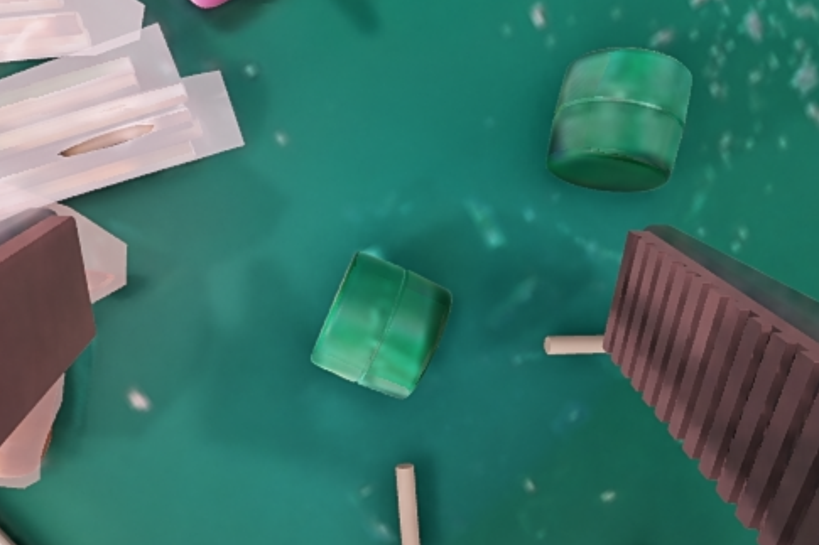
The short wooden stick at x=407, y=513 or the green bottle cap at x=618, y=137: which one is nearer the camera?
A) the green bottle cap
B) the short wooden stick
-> A)
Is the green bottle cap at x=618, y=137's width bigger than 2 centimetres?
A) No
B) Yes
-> B)
